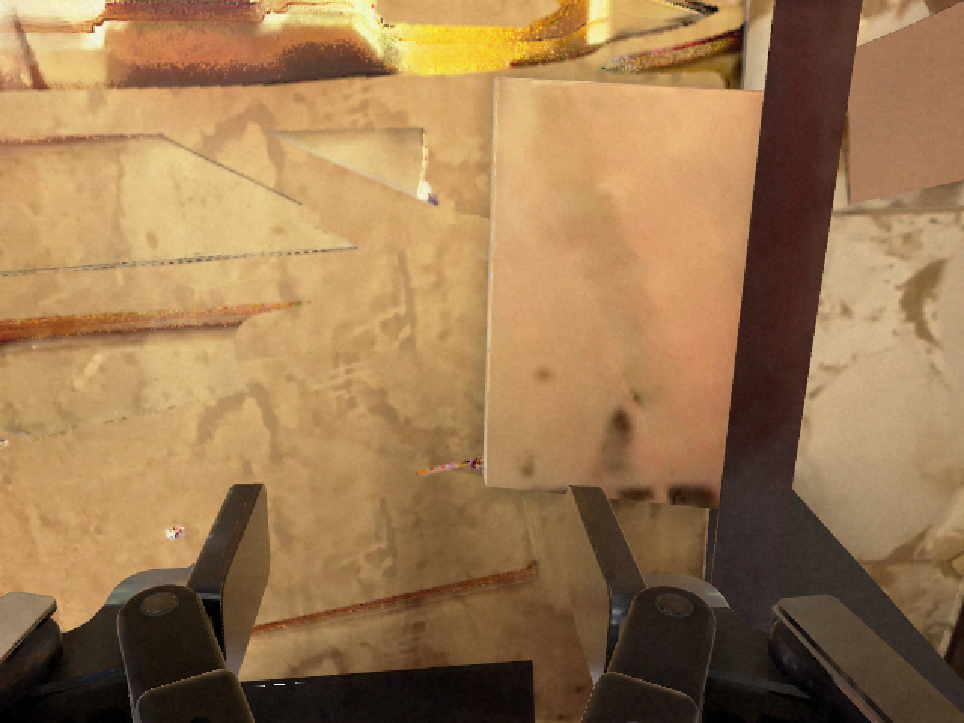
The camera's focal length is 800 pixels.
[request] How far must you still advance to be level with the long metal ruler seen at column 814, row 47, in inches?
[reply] 5
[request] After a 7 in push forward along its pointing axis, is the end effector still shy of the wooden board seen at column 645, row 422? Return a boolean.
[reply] False
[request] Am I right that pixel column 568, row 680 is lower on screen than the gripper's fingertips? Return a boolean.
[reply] True
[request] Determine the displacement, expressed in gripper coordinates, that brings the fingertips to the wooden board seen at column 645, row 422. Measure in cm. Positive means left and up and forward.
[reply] (-8, -3, 12)
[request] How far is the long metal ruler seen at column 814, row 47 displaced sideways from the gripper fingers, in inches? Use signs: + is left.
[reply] -5
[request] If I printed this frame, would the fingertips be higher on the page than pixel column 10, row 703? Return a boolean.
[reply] True
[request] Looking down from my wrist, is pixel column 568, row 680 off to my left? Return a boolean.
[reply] False
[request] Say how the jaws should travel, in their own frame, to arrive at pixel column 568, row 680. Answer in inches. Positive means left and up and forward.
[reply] (-3, -6, 5)
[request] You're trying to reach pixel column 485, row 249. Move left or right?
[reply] right
